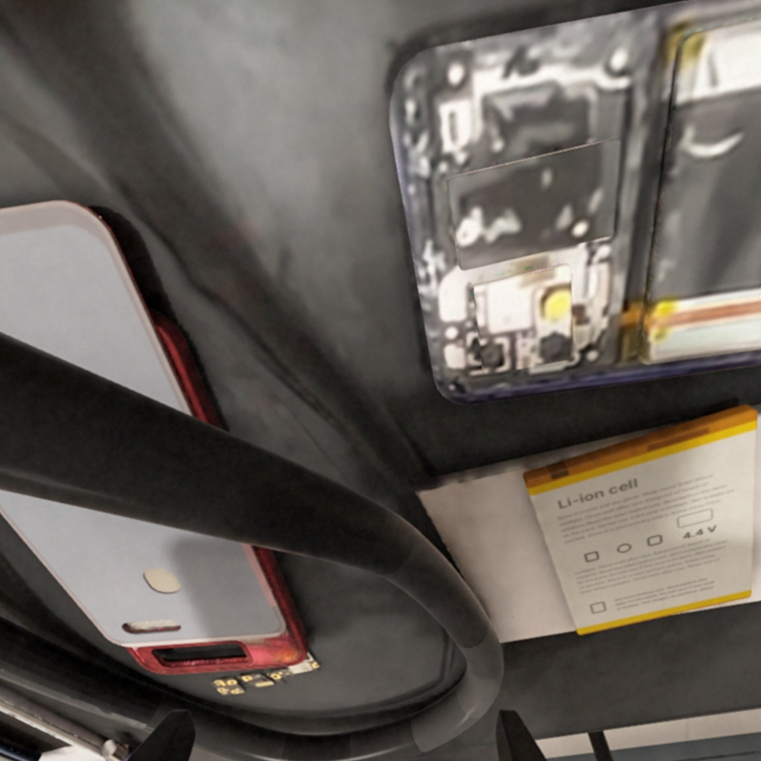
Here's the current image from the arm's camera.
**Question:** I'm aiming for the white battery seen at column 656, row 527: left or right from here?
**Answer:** Right.

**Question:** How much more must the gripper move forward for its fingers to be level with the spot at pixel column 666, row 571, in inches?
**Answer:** 1.8 inches.

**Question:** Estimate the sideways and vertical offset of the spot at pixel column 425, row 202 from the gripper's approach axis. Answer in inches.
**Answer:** Right 0.7 inches, up 4.6 inches.

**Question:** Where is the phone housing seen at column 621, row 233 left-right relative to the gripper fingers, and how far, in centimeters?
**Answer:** Right 6.2 centimeters.

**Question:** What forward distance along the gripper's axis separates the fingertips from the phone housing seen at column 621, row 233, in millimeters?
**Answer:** 32 millimeters.

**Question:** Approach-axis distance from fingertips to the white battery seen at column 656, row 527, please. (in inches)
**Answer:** 1.7 inches.

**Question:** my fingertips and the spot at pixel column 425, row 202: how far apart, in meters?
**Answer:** 0.122 meters.

